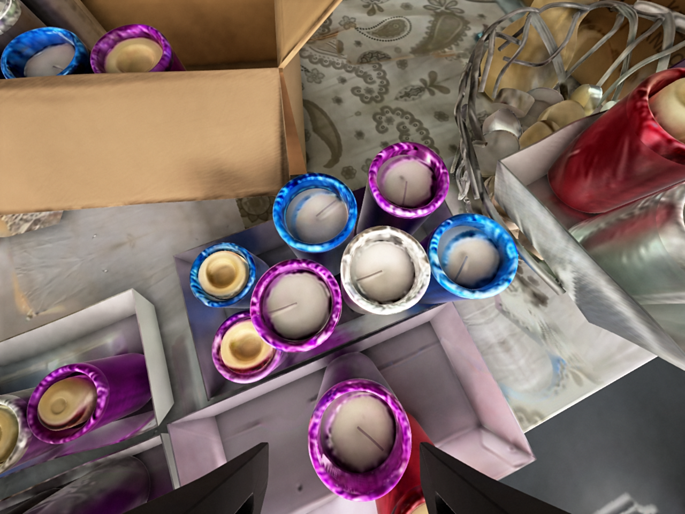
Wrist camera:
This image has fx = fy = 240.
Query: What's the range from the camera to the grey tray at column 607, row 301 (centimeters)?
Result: The grey tray at column 607, row 301 sits about 11.9cm away.
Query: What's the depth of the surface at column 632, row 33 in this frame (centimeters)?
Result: Maybe 20.8cm.
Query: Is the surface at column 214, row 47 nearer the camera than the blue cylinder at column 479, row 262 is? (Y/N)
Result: N.
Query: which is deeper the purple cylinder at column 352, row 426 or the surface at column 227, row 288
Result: The surface at column 227, row 288 is the farther one.
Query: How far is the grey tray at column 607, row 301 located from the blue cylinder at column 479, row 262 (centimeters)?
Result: Roughly 5.8cm in a straight line.
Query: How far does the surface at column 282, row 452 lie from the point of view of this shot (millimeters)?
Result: The surface at column 282, row 452 sits about 211mm away.
